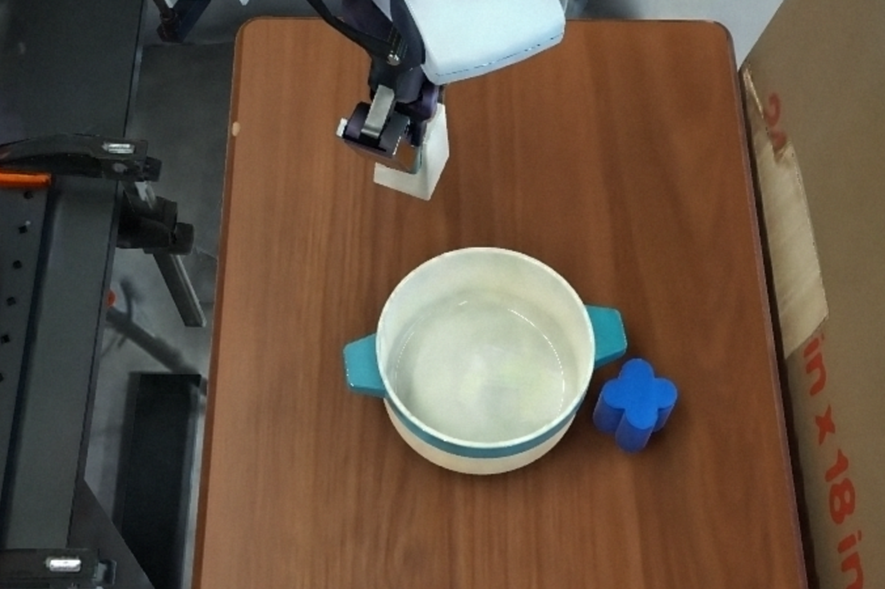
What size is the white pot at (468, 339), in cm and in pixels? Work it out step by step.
Physical size ≈ 13.2 cm
Edge pixels: (408, 444), (555, 272)
Size in the image = √((555 − 408)² + (444 − 272)²) = 226 px
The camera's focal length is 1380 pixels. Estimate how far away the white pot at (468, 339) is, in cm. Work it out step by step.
Depth = focal length × physical size / size in the image = 1380 × 13.2 / 226 = 80.6 cm
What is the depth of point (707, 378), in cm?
84.2
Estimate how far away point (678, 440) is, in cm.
82.2
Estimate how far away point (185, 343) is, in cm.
166.3
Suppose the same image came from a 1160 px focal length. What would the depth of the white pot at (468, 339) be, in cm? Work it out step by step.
Depth = focal length × physical size / size in the image = 1160 × 13.2 / 226 = 67.8 cm
